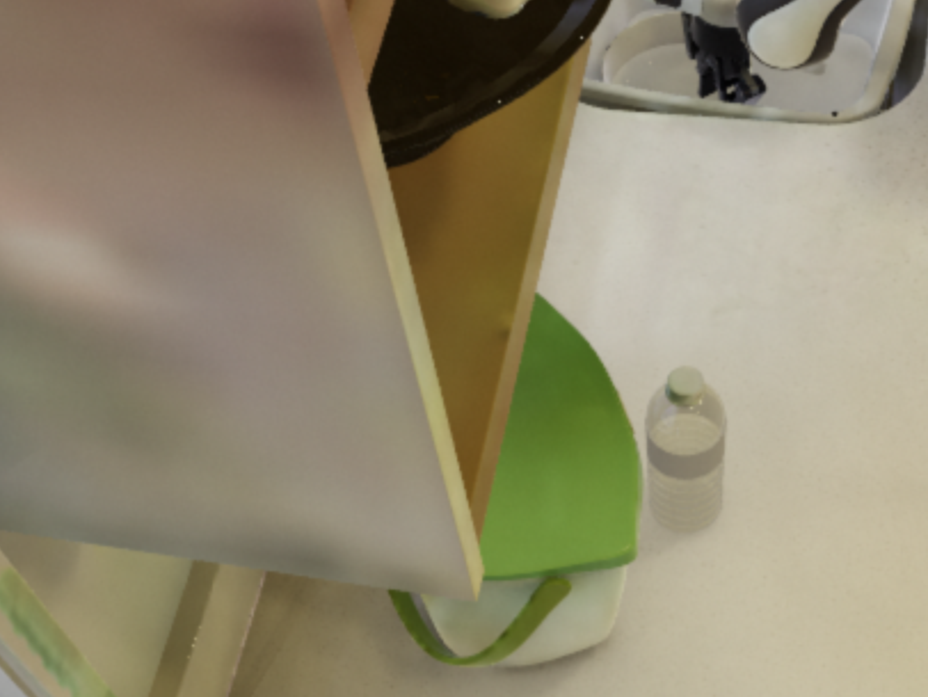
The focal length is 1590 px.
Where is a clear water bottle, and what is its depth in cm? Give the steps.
Location: (670, 442)
Edge pixels: (646, 457), (724, 457)
Size in pixels = 724 - 646 = 78 px
True size ~ 6.3 cm
Distance from the camera = focal length * true size / size in pixels = 1590 * 6.3 / 78 = 128.4 cm
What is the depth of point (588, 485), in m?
1.184
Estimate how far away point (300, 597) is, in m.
1.424
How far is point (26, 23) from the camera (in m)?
0.525
